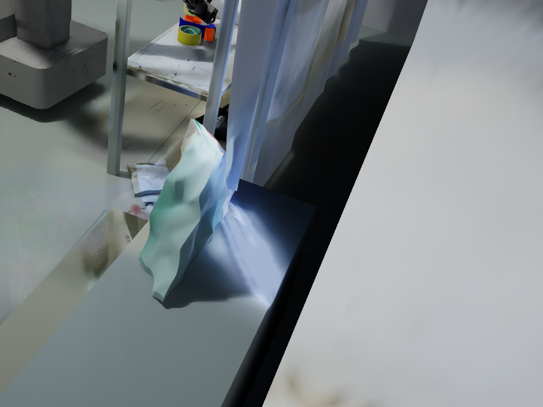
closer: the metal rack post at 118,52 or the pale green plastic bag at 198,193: the pale green plastic bag
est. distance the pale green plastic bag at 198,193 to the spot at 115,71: 1.0 meters
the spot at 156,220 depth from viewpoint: 1.6 meters
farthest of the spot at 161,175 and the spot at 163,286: the spot at 161,175
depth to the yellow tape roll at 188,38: 2.6 meters
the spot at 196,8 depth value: 2.5 meters
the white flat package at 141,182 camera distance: 2.6 meters
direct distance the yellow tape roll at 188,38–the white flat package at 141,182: 0.6 meters
